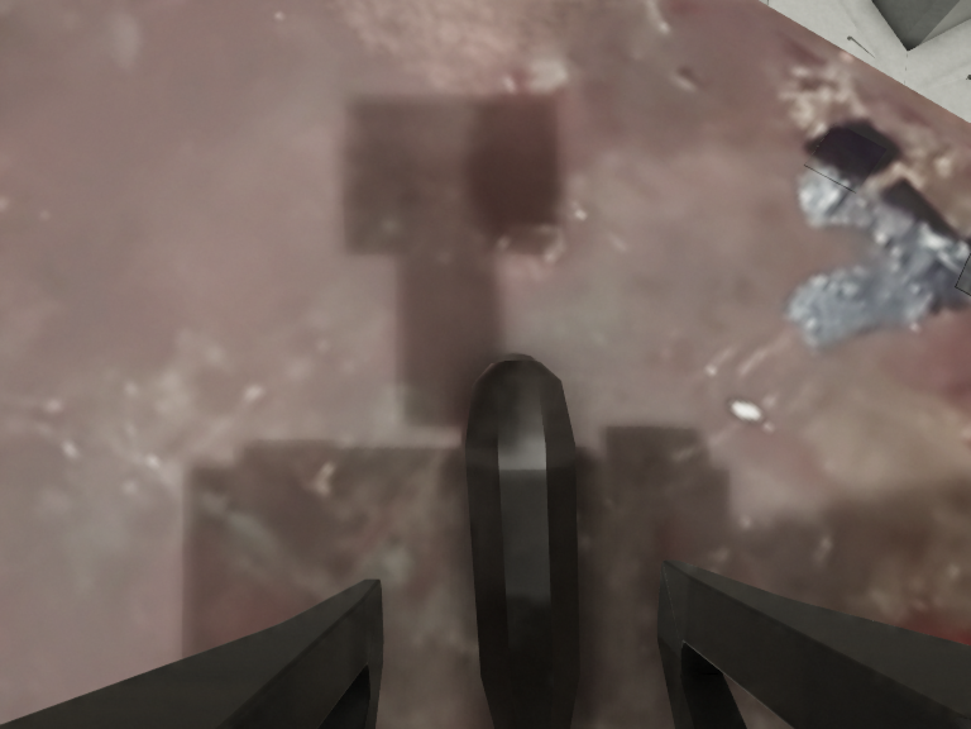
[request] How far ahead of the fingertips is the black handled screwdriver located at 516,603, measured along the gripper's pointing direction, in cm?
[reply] 0.7 centimetres
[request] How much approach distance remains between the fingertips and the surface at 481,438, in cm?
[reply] 2.1 centimetres
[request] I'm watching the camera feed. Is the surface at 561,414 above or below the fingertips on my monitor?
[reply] above
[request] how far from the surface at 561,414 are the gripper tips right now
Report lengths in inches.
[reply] 1.4 inches
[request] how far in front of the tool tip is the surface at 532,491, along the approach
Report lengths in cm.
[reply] 1.4 centimetres
